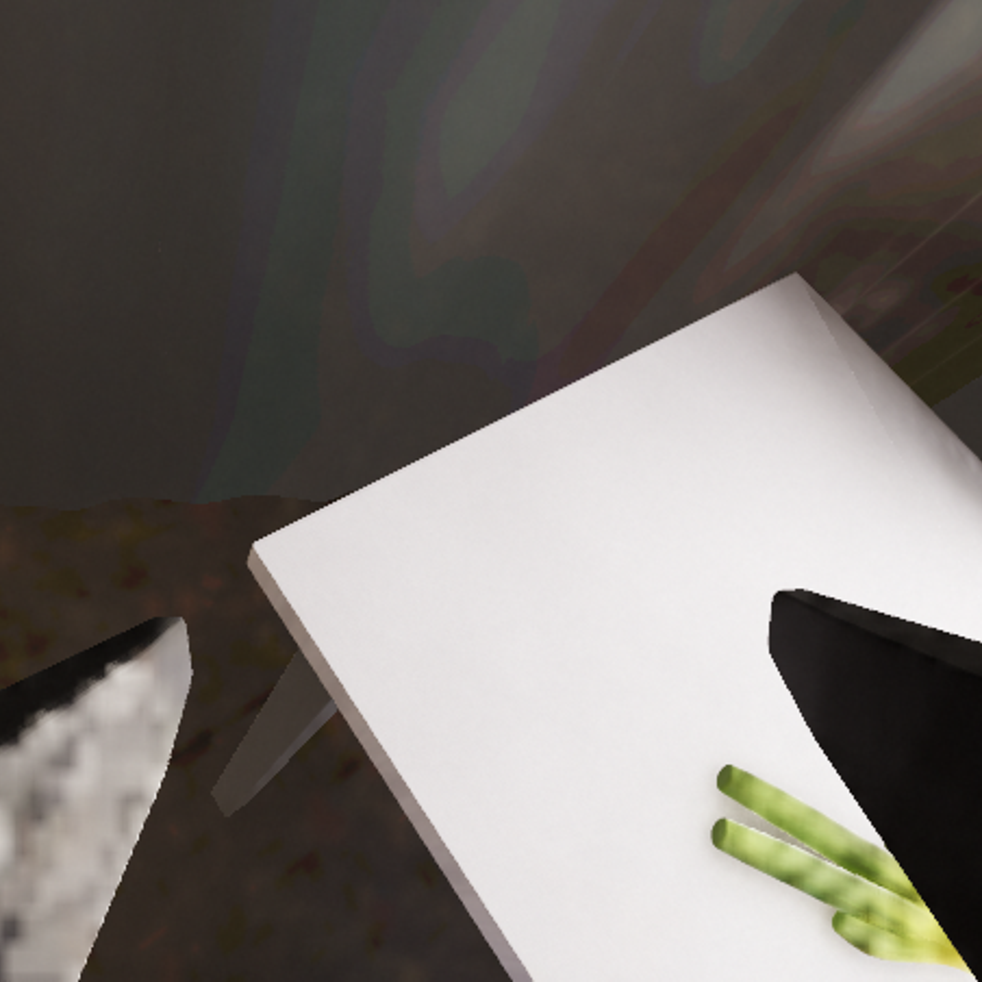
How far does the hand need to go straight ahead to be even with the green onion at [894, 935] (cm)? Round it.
Around 19 centimetres.
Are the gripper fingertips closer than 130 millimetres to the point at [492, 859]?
Nope.
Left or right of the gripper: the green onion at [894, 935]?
Right.
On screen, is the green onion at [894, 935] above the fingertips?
Nope.
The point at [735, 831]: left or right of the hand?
Right.
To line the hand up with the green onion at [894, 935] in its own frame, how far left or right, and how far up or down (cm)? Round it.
Right: 23 centimetres; down: 28 centimetres.
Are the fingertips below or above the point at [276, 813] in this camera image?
Above.
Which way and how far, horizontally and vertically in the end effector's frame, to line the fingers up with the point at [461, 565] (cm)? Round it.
Right: 2 centimetres; down: 11 centimetres.
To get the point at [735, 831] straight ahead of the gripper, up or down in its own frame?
Down.
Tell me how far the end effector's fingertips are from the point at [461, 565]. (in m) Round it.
Around 0.31 metres.
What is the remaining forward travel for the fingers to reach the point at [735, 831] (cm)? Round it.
Around 20 centimetres.
